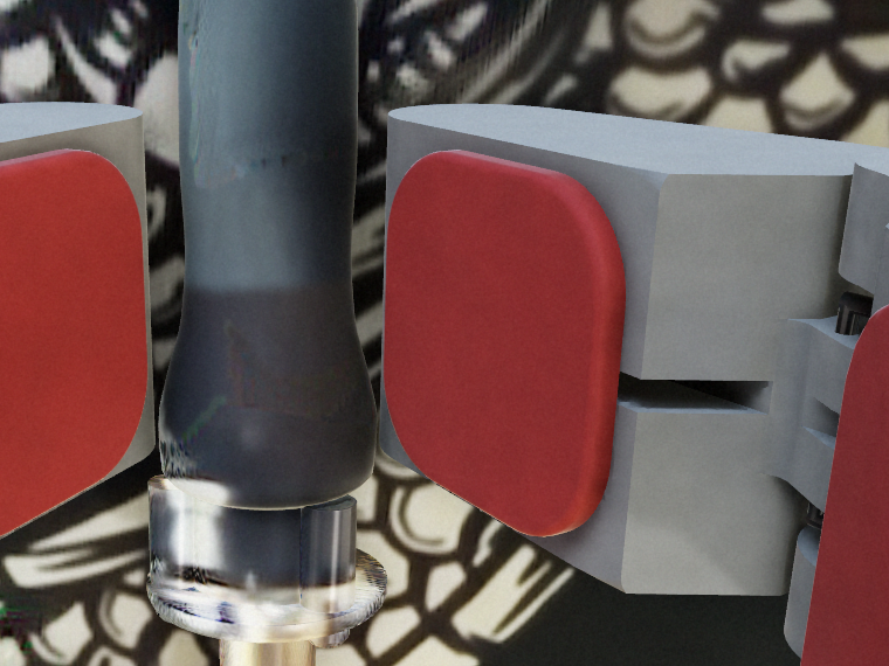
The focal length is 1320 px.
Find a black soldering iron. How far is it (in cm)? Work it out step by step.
Location: (276, 151)
Edge pixels: (159, 442), (376, 442)
Apparent size = 376 - 159 = 217 px
True size: about 2.2 cm
Distance from the camera = focal length * true size / apparent size = 1320 * 2.2 / 217 = 13.4 cm
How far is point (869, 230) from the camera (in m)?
0.089
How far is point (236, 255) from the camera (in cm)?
12.7
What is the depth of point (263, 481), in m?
0.130
